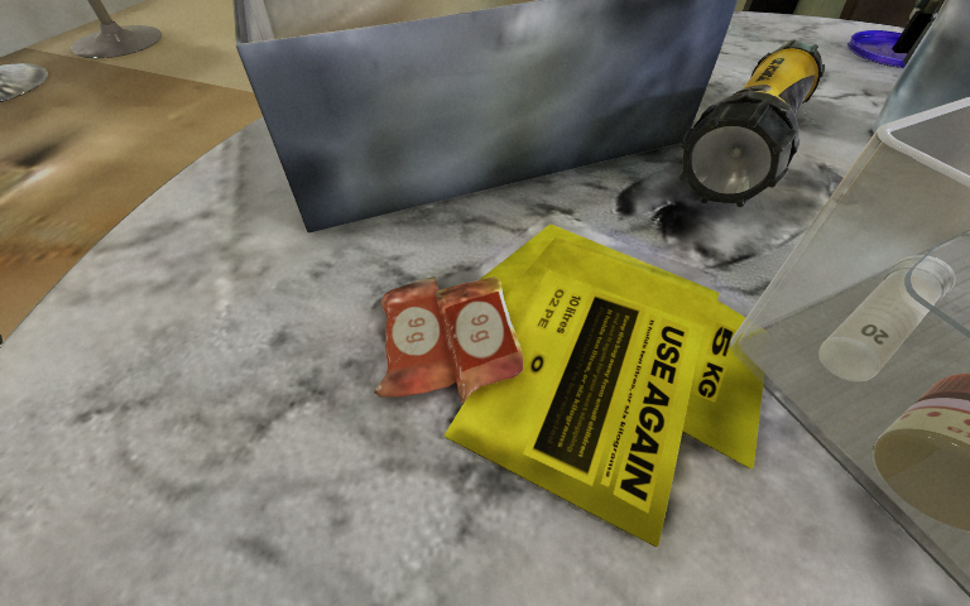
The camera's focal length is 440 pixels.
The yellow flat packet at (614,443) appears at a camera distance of 20.0 cm.
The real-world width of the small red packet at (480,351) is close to 3.6 cm.
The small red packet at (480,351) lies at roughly 22.4 cm from the camera.
